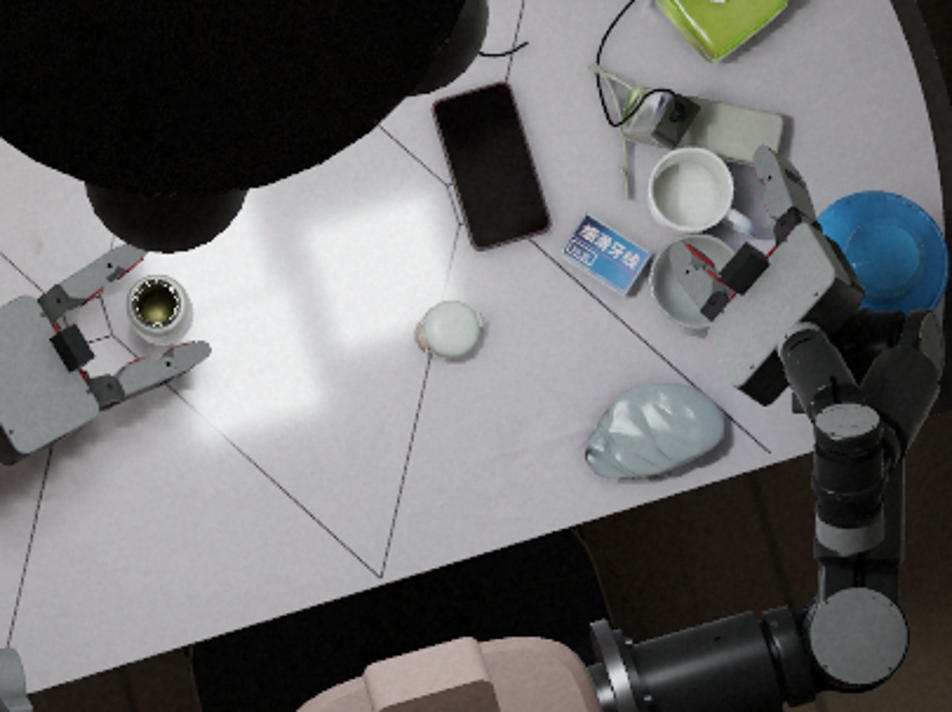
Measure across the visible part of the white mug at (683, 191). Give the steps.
Real size ~ 9.1 cm
Opposite edges: (646, 191), (733, 191)
Apparent size = 733 - 646 = 87 px
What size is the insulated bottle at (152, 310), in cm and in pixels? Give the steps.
Real size ~ 6.9 cm
Opposite edges: (127, 310), (192, 310)
Apparent size = 192 - 127 = 65 px
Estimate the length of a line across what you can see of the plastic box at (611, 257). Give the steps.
Real size ~ 8.1 cm
Opposite edges: (571, 232), (637, 274)
Apparent size = sqrt((637 - 571)**2 + (274 - 232)**2) = 78 px
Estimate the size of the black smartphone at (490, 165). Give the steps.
Real size ~ 16.7 cm
Opposite edges: (468, 89), (513, 241)
Apparent size = sqrt((513 - 468)**2 + (241 - 89)**2) = 159 px
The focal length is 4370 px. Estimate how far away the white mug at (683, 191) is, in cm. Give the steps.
Depth = focal length * real size / apparent size = 4370 * 9.1 / 87 = 457.1 cm
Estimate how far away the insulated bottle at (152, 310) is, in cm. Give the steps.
Depth = focal length * real size / apparent size = 4370 * 6.9 / 65 = 463.9 cm
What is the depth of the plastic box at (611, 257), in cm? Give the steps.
Depth = focal length * real size / apparent size = 4370 * 8.1 / 78 = 453.8 cm
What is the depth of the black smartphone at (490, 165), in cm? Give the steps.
Depth = focal length * real size / apparent size = 4370 * 16.7 / 159 = 459.0 cm
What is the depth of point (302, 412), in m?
4.587
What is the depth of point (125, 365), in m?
4.441
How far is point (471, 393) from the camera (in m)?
4.582
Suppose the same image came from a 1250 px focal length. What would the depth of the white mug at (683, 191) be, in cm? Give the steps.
Depth = focal length * real size / apparent size = 1250 * 9.1 / 87 = 130.7 cm
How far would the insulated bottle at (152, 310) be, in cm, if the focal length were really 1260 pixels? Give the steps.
Depth = focal length * real size / apparent size = 1260 * 6.9 / 65 = 133.8 cm
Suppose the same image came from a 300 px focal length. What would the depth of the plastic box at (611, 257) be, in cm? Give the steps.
Depth = focal length * real size / apparent size = 300 * 8.1 / 78 = 31.2 cm
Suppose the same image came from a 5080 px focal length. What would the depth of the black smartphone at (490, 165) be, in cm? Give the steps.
Depth = focal length * real size / apparent size = 5080 * 16.7 / 159 = 533.6 cm
